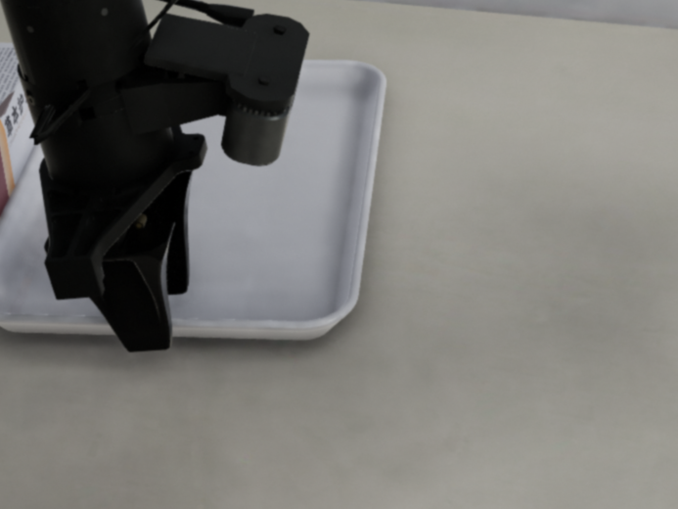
(1) Distance from camera: which is greater, pixel 546,270 or pixel 286,54?
Solution: Pixel 546,270
(2) Estimate the camera's range to pixel 444,263.
Solution: Approx. 0.813 m
(3) If I drew a straight line from pixel 617,203 to pixel 546,270, how long would it be?
Solution: Approx. 0.074 m
(4) Please report the distance between the lens and pixel 481,306.
Solution: Approx. 0.782 m
(5) Estimate, in the real 3D scene, the distance from pixel 444,263 to pixel 274,310.
Solution: Approx. 0.095 m
